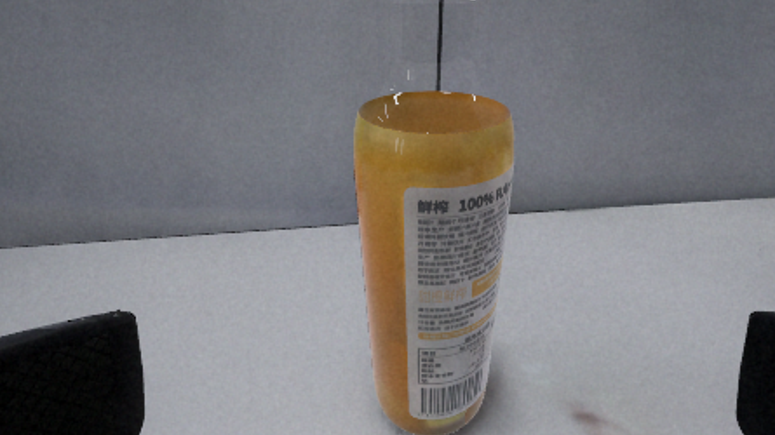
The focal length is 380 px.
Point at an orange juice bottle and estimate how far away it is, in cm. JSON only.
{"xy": [451, 228], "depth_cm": 11.1}
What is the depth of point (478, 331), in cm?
13.8
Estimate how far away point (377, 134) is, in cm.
10.6
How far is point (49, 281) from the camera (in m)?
0.25
